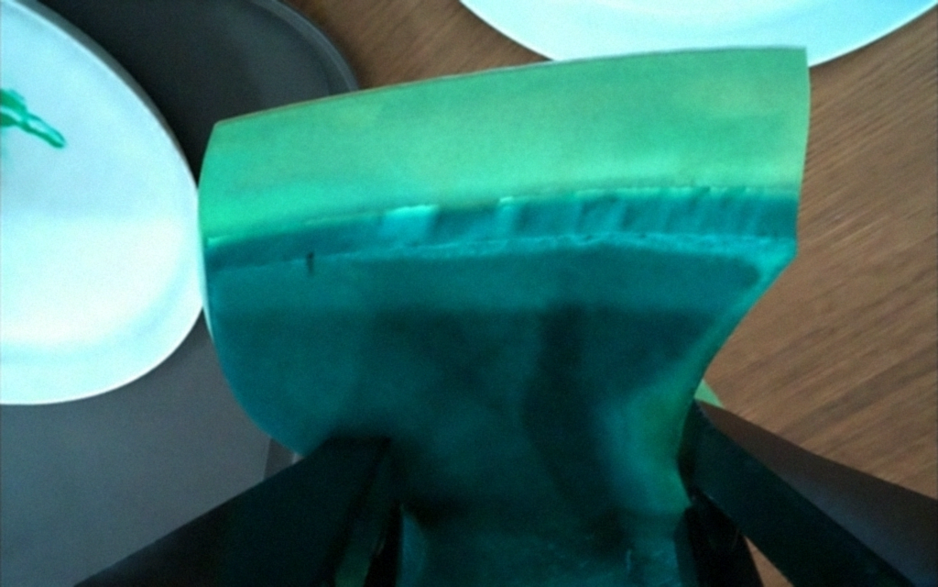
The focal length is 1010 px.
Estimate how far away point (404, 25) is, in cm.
31.3
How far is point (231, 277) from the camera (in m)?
0.104
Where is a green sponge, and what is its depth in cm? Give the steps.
Position in the image: (648, 186)
Endpoints: (205, 315), (745, 315)
Span in pixels = 745 - 205 = 540 px
Real span ~ 6.0 cm
Depth = focal length * real span / span in pixels = 1010 * 6.0 / 540 = 11.2 cm
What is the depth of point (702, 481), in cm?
13.5
